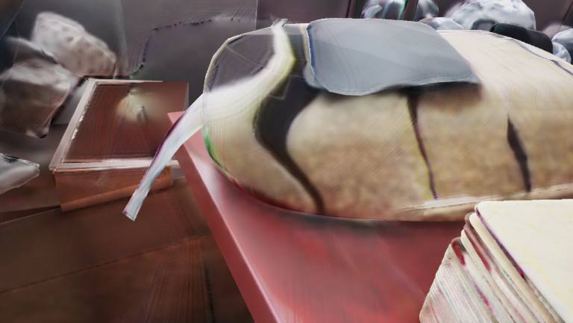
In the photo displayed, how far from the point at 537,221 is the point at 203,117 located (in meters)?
0.337

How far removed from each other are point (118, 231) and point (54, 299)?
0.452ft

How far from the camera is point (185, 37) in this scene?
49.94 inches

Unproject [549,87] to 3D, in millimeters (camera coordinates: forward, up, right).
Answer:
(407, 77, 274)

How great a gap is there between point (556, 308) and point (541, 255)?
4.1 centimetres

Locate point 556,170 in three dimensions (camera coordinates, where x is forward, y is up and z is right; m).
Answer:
(0.420, -0.009, 0.291)

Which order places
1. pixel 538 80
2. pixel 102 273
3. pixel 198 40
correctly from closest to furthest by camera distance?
1. pixel 538 80
2. pixel 102 273
3. pixel 198 40

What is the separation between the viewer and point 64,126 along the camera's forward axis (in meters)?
1.267

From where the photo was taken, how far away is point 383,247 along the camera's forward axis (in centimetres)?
42.1

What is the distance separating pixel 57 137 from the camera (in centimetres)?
121.5

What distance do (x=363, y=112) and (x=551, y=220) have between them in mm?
168

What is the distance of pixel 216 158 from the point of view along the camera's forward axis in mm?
458

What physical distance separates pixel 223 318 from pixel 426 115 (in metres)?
0.656

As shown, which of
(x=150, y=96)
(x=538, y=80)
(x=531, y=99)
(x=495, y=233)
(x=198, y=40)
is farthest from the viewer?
(x=198, y=40)

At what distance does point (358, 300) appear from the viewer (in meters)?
0.361

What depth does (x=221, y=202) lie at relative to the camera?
452 millimetres

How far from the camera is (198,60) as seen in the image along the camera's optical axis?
1325 mm

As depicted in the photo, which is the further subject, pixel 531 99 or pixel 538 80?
pixel 538 80

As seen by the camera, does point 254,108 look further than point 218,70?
No

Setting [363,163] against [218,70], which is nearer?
[363,163]

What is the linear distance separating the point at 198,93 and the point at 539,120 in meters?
1.170

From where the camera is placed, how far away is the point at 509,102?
15.10 inches

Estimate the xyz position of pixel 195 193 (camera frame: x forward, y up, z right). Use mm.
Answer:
(516, -42, -120)
